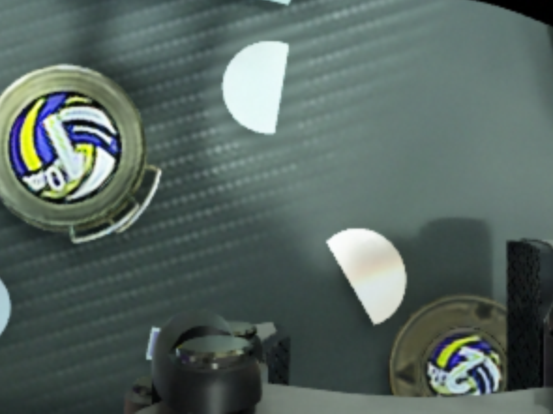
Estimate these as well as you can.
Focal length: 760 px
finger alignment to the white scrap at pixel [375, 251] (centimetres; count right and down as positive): -0.4, -2.0
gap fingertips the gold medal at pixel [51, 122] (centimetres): 10.0
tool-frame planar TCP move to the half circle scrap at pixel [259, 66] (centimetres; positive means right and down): -3.3, -6.6
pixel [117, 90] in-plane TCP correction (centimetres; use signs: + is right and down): -6.7, -6.0
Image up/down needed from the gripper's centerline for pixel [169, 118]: up
